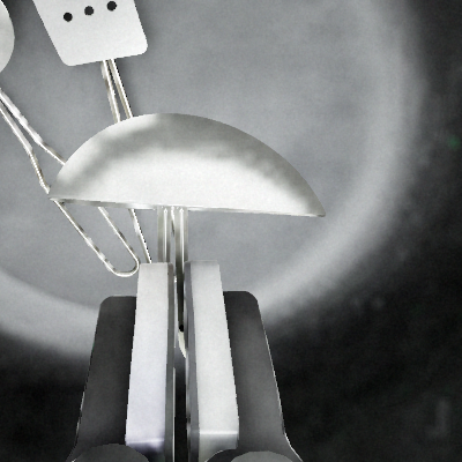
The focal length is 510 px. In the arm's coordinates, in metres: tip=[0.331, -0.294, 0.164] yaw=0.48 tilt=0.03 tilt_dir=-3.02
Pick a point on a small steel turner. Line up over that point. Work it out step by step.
Small steel turner: at (120, 34)
Spot straight below the gripper: (180, 98)
Gap right in the image ≈ -0.020 m
Gap up in the image ≈ 0.023 m
Image right, in the arm's axes = (cos(yaw), sin(yaw)) = (cos(0.48), sin(0.48)) = (0.887, 0.462)
Image up, in the arm's axes = (-sin(yaw), cos(yaw)) = (-0.462, 0.887)
Move = gap right · image right + gap up · image up = -0.020 · (0.887, 0.462) + 0.023 · (-0.462, 0.887) = (-0.028, 0.011) m
Target = tip + move = (0.331, -0.294) + (-0.028, 0.011) = (0.303, -0.283) m
Distance to move = √((-0.028)² + 0.011²) = 0.030 m
Lined up before moving (within 0.02 m)? 0.030 ≥ 0.02, so no
